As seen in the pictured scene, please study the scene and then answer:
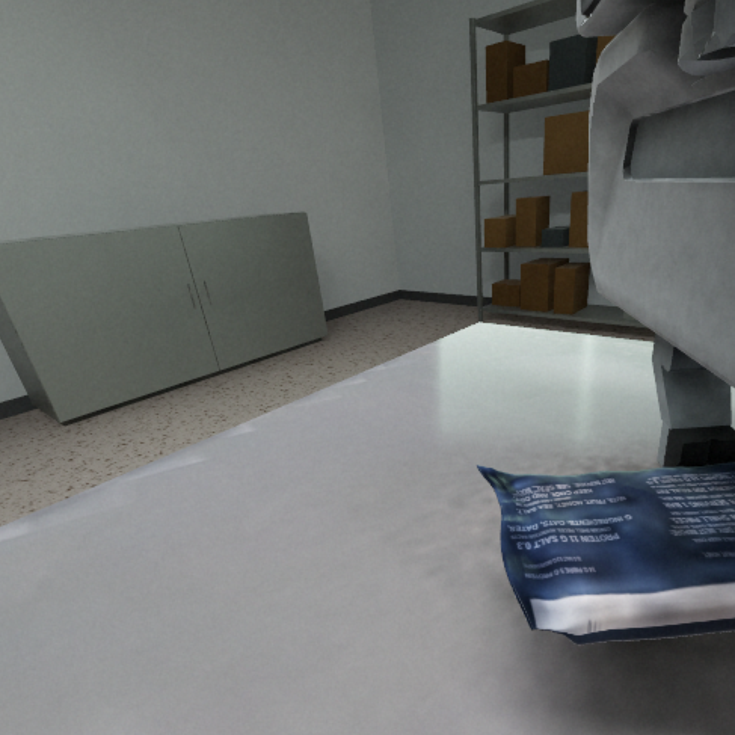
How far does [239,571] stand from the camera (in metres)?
0.186

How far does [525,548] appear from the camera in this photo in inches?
4.29

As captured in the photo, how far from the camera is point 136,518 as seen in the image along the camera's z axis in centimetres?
23.4

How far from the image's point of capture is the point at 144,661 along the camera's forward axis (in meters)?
0.152

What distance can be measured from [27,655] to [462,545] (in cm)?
15.1

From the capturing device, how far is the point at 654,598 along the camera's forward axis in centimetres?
8.7

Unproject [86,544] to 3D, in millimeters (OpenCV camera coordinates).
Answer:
(-119, 79, 220)

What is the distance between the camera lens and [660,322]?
4.85 inches

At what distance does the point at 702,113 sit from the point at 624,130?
42mm

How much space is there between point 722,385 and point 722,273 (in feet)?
0.193

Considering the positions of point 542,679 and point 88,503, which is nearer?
point 542,679

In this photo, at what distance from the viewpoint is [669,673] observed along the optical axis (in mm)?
113

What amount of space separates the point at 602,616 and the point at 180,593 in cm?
15.2

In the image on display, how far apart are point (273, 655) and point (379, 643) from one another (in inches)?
1.30

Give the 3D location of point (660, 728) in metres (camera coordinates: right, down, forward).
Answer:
(0.074, 0.091, 0.101)

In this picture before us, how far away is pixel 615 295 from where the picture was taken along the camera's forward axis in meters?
0.158

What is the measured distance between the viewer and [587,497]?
12.3 centimetres

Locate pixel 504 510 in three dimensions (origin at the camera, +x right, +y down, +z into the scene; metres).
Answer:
(0.038, 0.040, 0.124)
